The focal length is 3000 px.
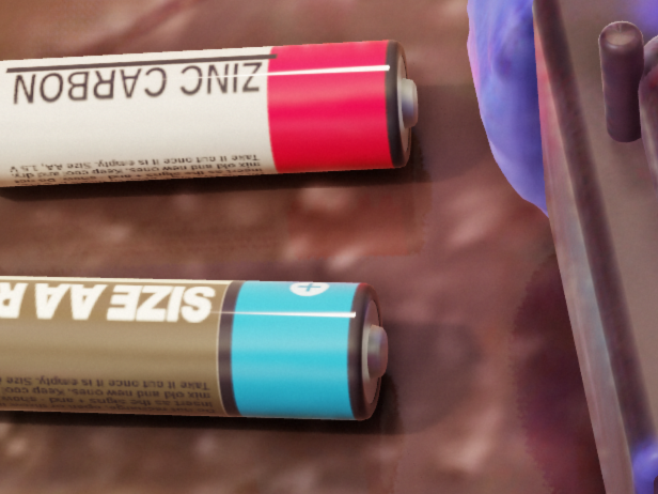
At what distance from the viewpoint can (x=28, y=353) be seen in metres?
0.308

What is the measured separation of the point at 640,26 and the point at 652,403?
0.042 metres

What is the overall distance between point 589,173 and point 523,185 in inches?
1.67

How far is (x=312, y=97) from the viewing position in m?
0.325

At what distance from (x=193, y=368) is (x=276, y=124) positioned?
34mm

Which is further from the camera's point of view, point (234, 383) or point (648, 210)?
point (234, 383)

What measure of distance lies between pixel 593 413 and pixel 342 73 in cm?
6.2

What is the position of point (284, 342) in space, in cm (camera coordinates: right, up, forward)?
(-0.4, -1.0, 30.3)

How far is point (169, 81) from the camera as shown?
32.8 cm

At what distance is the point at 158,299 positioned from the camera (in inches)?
12.10

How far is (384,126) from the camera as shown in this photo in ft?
1.064

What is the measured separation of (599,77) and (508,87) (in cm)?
2.6

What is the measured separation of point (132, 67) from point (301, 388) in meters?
0.047

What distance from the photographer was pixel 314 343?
0.302 metres

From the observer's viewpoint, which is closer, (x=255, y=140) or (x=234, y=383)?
(x=234, y=383)

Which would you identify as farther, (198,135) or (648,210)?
(198,135)

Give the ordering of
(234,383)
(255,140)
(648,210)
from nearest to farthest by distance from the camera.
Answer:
1. (648,210)
2. (234,383)
3. (255,140)

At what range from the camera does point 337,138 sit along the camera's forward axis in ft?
1.068

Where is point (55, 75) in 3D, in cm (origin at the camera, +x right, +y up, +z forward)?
(-3.0, 1.9, 33.1)

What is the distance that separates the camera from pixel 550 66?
27.4 cm

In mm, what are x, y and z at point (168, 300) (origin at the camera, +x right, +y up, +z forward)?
(-16, -6, 307)

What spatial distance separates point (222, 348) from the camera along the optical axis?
0.997 ft

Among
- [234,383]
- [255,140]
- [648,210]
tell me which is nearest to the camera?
[648,210]
